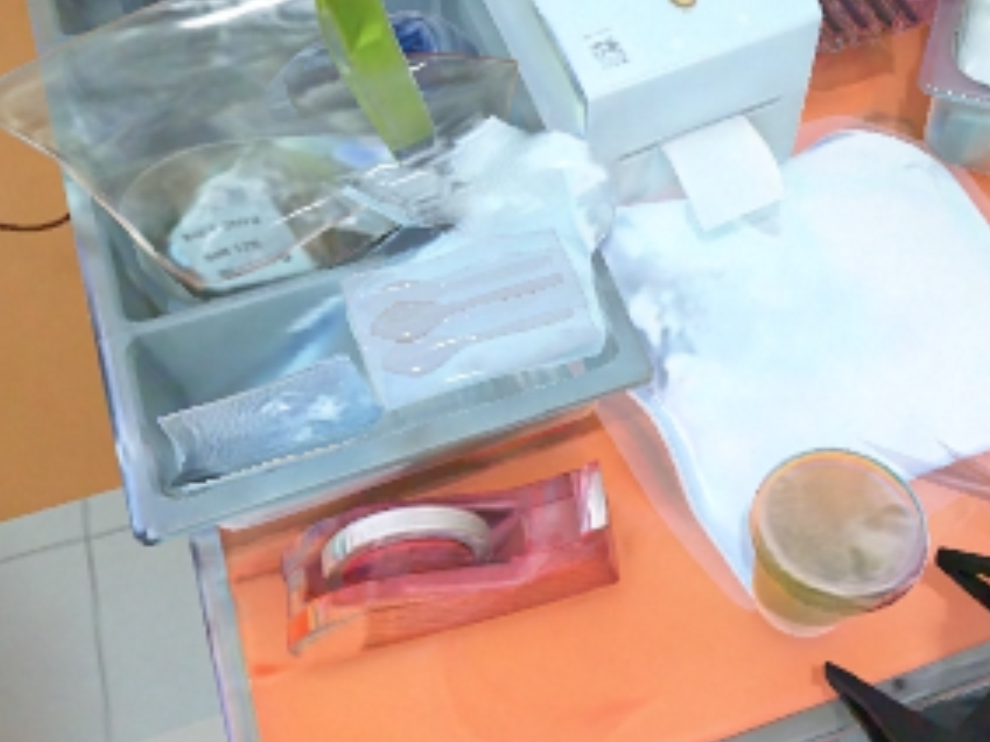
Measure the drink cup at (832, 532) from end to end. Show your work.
True size ~ 9.4 cm
Edges: (752, 567), (915, 498)
Size in the image = sqrt((915 - 752)**2 + (567 - 498)**2) = 177 px
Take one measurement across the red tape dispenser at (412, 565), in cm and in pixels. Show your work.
True size ~ 17.9 cm
Edges: (287, 600), (608, 513)
Size in the image = sqrt((608 - 287)**2 + (600 - 513)**2) = 333 px
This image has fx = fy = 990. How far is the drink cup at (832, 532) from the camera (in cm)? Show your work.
Depth = focal length * true size / size in the image = 990 * 9.4 / 177 = 52.6 cm
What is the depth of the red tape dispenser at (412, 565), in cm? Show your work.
Depth = focal length * true size / size in the image = 990 * 17.9 / 333 = 53.2 cm
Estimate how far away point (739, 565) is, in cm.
59.7
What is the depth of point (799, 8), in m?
0.614
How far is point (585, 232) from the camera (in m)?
0.564
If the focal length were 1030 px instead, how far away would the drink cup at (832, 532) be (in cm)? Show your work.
Depth = focal length * true size / size in the image = 1030 * 9.4 / 177 = 54.7 cm
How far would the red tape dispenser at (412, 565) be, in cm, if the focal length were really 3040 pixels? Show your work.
Depth = focal length * true size / size in the image = 3040 * 17.9 / 333 = 163.4 cm
